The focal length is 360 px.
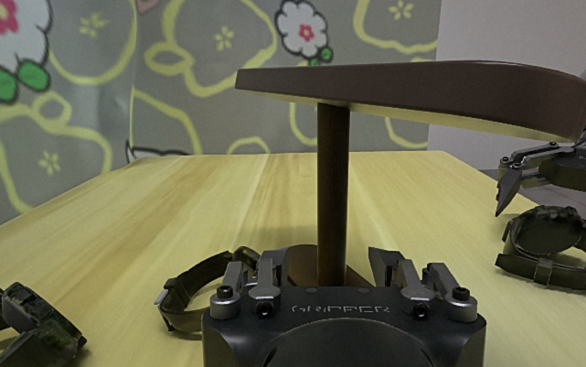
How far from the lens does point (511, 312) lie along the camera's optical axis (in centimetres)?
22.5

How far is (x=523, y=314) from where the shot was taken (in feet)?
0.731

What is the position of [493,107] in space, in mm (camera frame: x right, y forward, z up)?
(54, 95, 20)

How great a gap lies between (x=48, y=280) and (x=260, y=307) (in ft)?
0.817

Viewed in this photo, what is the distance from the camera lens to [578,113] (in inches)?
3.71

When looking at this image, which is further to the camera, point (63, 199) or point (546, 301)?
point (63, 199)

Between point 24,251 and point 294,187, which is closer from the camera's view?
point 24,251

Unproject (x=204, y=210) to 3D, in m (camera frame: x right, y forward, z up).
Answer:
(-0.103, 0.417, -0.031)

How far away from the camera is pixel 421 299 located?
0.112 meters

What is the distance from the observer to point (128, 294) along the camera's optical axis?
0.260m

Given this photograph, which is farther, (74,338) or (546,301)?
(546,301)

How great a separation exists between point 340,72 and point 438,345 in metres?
0.112

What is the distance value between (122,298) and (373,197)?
0.299 meters

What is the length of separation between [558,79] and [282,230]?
288 millimetres

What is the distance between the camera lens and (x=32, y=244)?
34.3 centimetres

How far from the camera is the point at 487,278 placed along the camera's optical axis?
0.863 feet

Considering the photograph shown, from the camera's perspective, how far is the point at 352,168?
22.58 inches
